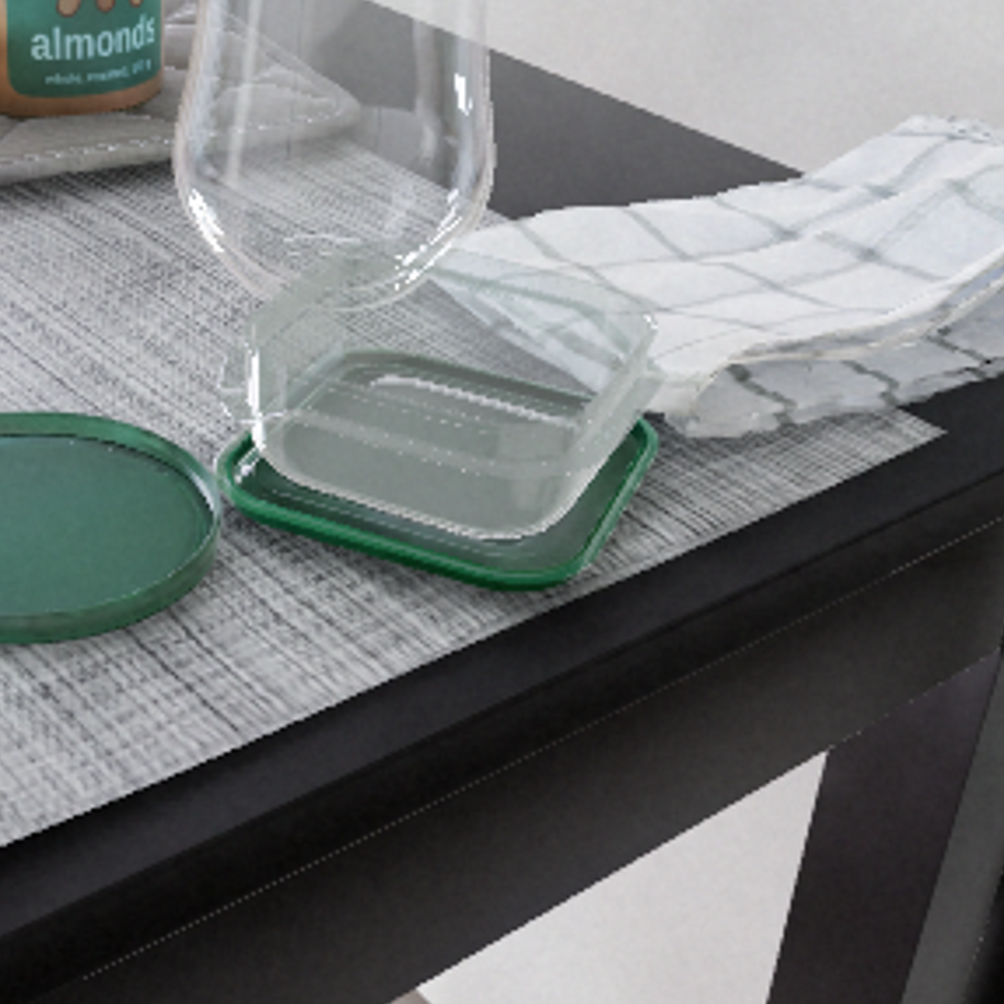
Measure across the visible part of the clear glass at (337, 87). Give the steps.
Physical size ≈ 8.2 cm
Edge pixels: (185, 87), (489, 87)
Size in pixels = 489 - 185 = 304 px
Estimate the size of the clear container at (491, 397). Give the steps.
Physical size ≈ 8.9 cm
Edge pixels: (242, 331), (625, 434)
Size in pixels = √((625 - 242)² + (434 - 331)²) = 397 px
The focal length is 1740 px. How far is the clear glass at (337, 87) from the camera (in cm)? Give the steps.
Distance from the camera = focal length · physical size / size in pixels = 1740 · 8.2 / 304 = 46.9 cm
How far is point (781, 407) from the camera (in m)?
0.44
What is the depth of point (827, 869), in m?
0.62
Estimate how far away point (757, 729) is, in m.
0.45
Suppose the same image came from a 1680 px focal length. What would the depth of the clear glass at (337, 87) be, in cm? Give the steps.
Distance from the camera = focal length · physical size / size in pixels = 1680 · 8.2 / 304 = 45.3 cm
